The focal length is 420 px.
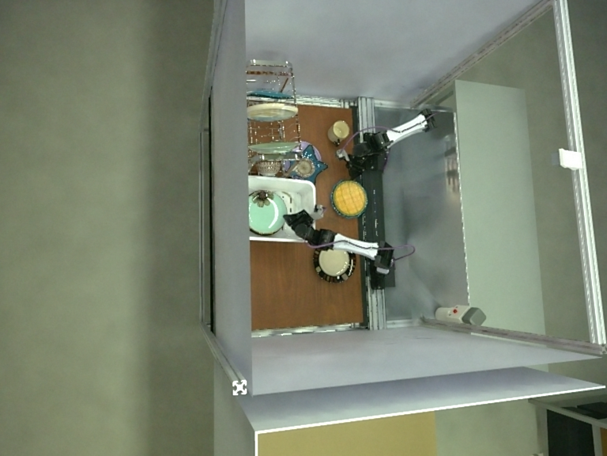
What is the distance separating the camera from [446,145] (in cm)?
236.6

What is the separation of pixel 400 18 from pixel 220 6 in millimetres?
656

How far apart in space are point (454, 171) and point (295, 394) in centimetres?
160.7

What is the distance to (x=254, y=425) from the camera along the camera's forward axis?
100.8 centimetres

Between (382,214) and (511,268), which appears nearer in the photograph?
(382,214)

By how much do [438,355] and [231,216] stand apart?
808 mm

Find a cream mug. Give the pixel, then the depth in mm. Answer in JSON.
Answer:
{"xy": [335, 136], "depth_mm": 2097}

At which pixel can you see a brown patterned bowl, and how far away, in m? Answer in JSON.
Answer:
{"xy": [264, 168], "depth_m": 1.915}

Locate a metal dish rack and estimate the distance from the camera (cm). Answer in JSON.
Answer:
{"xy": [291, 157], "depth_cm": 165.4}

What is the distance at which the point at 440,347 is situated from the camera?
5.105ft

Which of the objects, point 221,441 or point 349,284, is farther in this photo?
point 349,284

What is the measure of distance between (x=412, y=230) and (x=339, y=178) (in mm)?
478

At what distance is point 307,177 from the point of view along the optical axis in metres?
2.072

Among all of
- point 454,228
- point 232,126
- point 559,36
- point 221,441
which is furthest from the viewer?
point 454,228

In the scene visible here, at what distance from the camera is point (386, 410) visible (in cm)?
109.6

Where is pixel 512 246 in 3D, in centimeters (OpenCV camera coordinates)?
(121.2, 10.8, 246.3)

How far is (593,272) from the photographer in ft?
4.337

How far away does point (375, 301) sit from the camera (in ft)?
7.000

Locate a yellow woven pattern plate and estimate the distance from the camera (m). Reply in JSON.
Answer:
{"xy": [344, 193], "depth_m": 2.138}

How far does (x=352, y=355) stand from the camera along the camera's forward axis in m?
1.438

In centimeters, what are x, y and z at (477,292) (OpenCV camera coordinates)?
(96.6, 35.7, 235.6)

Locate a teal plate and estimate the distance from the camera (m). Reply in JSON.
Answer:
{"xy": [257, 93], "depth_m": 1.562}
